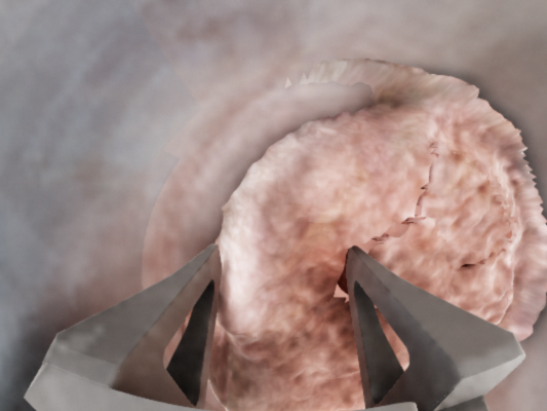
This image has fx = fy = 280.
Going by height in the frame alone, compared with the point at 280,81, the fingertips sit lower.
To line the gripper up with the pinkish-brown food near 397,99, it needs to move 0.06 meters to the right.
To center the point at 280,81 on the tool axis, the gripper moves 0.00 meters to the left and 0.07 meters up.
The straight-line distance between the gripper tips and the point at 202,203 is 0.05 meters.
